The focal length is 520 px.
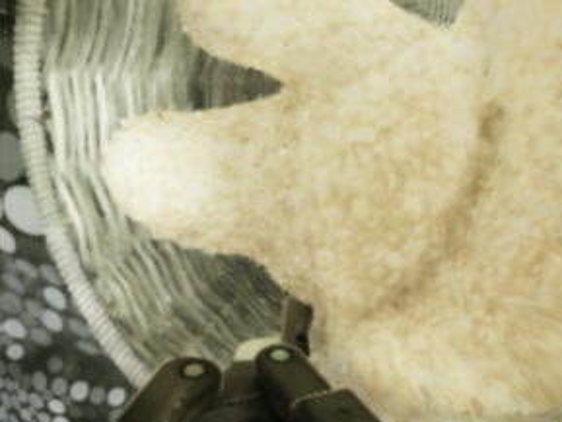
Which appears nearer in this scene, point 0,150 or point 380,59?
point 380,59

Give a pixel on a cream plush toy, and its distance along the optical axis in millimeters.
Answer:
(545, 234), 117 millimeters

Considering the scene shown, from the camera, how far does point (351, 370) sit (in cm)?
12.9

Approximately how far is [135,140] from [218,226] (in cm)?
3.2

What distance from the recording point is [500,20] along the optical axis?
0.420 ft

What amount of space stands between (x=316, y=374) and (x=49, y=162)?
133mm

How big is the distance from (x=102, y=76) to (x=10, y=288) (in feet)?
1.416

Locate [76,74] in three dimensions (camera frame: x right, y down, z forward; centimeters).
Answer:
(-7.1, -4.8, 19.8)

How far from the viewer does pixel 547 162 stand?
12.3 centimetres

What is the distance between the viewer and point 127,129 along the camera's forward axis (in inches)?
5.72

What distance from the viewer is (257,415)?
11.1cm

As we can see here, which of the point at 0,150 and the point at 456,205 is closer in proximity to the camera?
the point at 456,205

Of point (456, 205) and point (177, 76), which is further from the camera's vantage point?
point (177, 76)

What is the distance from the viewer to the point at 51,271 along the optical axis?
1.690ft

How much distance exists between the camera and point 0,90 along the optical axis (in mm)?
462

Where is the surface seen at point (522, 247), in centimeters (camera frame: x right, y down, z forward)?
(5.9, 0.9, 12.1)

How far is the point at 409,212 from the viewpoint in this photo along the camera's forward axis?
5.46 inches

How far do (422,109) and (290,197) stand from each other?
0.135 feet
